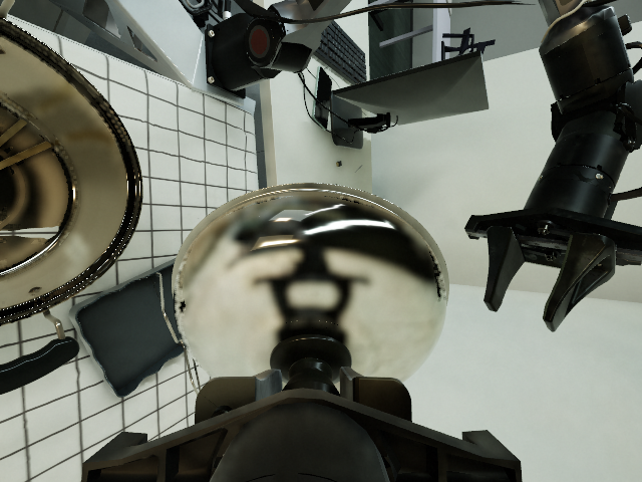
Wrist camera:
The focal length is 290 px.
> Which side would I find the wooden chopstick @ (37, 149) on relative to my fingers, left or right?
Left.
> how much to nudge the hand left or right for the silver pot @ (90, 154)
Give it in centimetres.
Left: 24 centimetres.
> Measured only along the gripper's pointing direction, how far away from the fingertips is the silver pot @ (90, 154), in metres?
0.11 metres.
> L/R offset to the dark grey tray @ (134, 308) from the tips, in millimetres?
Left: 257 millimetres.
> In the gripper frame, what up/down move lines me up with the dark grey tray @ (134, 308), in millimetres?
Up: 20 millimetres.
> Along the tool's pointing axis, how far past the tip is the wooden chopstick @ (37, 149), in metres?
0.10 metres.
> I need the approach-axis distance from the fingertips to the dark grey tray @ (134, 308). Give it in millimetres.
220 millimetres.
